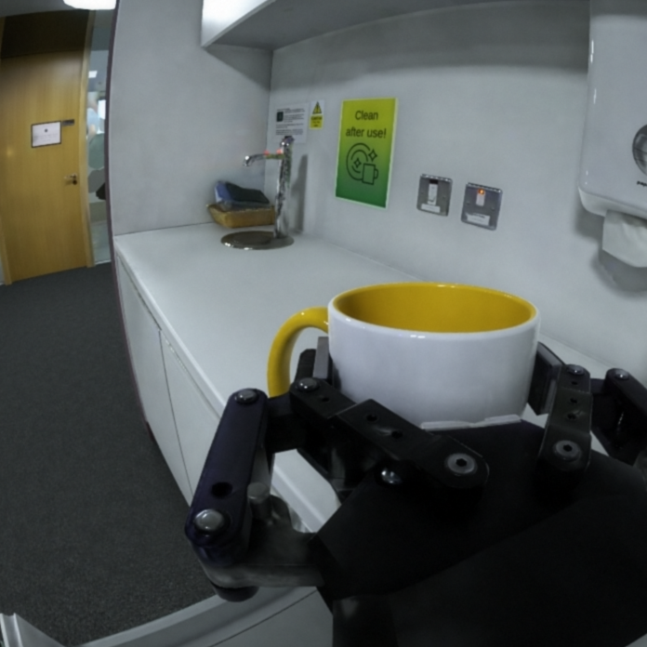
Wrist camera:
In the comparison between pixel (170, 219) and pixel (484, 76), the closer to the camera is pixel (484, 76).
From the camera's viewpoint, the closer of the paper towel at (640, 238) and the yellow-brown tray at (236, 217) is the paper towel.
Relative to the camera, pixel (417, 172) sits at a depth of 79 centimeters.
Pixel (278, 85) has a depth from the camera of 111 centimeters.
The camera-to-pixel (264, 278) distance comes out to 78 centimeters.
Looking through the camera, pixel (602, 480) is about 6 centimeters away.
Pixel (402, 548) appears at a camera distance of 6 centimeters.
